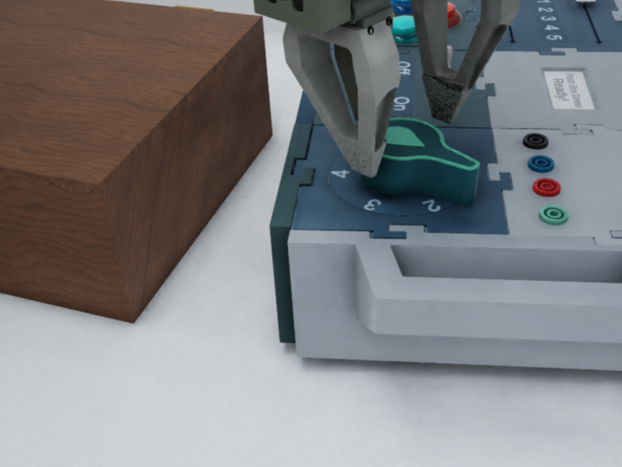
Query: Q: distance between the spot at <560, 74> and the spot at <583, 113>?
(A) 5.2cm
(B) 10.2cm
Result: (A) 5.2cm
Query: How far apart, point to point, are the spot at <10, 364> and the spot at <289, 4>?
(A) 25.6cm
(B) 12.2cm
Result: (A) 25.6cm
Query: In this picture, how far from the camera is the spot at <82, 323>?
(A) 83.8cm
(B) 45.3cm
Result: (B) 45.3cm
